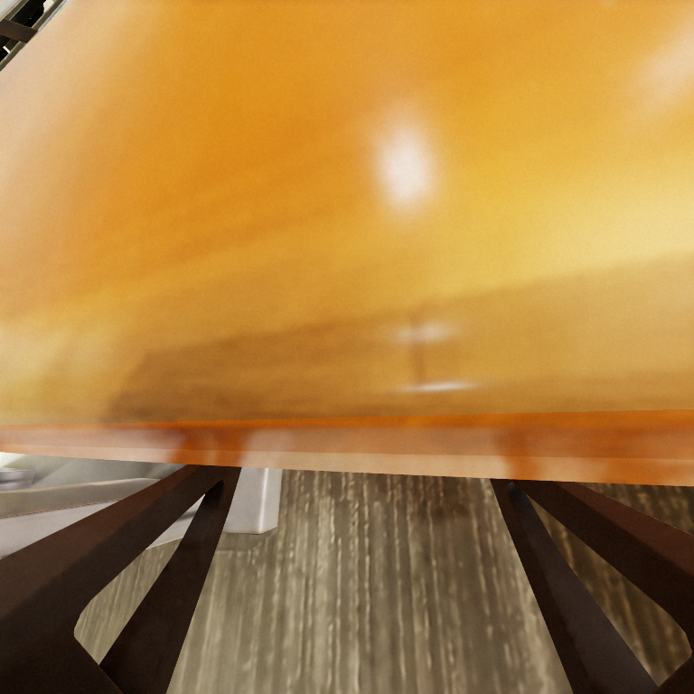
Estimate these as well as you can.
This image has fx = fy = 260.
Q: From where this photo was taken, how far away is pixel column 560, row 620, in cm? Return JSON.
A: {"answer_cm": 6.9}
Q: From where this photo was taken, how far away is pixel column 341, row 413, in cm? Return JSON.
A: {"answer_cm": 2.2}
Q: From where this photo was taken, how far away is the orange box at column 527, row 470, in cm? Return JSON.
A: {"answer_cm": 3.1}
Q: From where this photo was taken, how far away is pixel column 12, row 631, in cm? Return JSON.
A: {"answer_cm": 3.8}
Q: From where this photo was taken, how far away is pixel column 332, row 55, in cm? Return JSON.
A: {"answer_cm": 3.1}
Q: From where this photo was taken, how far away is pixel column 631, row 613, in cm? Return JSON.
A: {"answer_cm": 24.5}
